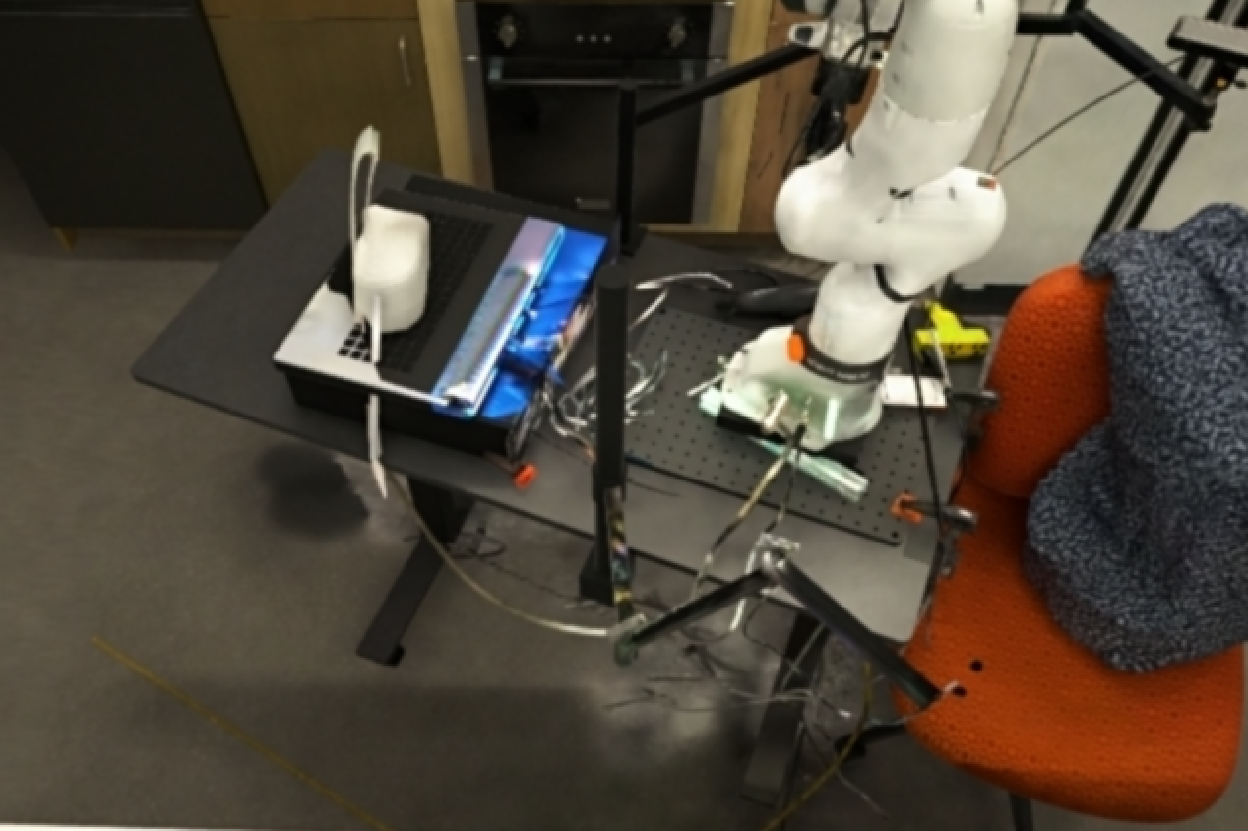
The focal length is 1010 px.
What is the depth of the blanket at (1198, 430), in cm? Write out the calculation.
Real size ≈ 65.9 cm
Opposite edges: (1147, 671), (1246, 210)
Apparent size = √((1246 − 1147)² + (671 − 210)²) = 472 px
Distance from the camera = focal length × real size ÷ apparent size = 1010 × 65.9 ÷ 472 = 141.0 cm
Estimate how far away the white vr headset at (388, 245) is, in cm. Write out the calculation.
Real size ≈ 10.7 cm
Opposite edges: (352, 245), (429, 245)
Apparent size = 429 − 352 = 77 px
Distance from the camera = focal length × real size ÷ apparent size = 1010 × 10.7 ÷ 77 = 140.4 cm
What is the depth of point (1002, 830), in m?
1.90
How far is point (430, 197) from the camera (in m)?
1.58
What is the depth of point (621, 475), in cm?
116.3
